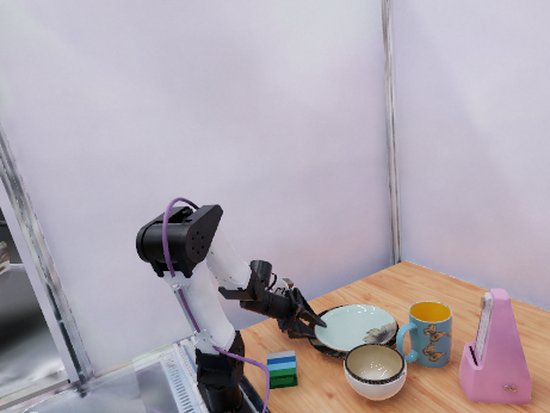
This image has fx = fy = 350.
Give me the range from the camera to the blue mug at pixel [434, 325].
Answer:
That's 26.3 inches.
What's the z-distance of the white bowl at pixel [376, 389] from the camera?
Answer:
About 23.6 inches from the camera.
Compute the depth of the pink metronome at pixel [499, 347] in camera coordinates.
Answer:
Roughly 22.8 inches from the viewpoint.
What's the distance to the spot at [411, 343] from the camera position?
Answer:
28.4 inches from the camera.
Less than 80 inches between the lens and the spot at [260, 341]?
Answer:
Yes
